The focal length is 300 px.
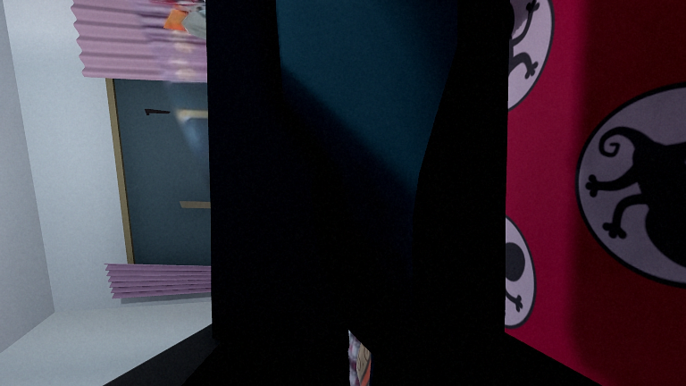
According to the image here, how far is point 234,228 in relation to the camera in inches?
2.64

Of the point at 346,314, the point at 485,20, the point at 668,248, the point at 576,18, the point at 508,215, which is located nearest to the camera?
the point at 485,20

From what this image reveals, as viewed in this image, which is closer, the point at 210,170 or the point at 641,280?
the point at 210,170

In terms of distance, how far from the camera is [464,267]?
0.066m

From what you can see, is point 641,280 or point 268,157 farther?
point 641,280

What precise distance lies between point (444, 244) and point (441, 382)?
3.1 centimetres

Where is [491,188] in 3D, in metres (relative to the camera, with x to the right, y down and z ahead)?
(0.032, -0.001, 0.065)

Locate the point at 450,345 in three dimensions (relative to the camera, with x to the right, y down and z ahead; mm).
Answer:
(24, 34, 67)

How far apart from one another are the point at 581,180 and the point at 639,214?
0.047m

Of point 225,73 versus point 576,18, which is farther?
point 576,18

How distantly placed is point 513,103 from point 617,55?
0.097 meters

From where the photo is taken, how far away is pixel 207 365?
0.197 ft

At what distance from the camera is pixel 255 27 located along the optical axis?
0.064 metres

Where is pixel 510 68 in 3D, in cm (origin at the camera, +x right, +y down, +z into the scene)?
(17.0, -12.6, 30.8)

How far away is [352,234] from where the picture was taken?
0.230 feet

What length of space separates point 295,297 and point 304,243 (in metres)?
0.012

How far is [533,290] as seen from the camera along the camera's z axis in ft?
0.926

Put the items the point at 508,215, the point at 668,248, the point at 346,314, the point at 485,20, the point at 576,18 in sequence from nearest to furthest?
1. the point at 485,20
2. the point at 346,314
3. the point at 668,248
4. the point at 576,18
5. the point at 508,215

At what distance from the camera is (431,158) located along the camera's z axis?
6.5cm

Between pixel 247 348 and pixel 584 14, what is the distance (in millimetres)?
314

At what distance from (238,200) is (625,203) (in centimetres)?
25.5

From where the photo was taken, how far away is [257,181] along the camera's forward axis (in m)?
0.066

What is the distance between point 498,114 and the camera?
0.064m
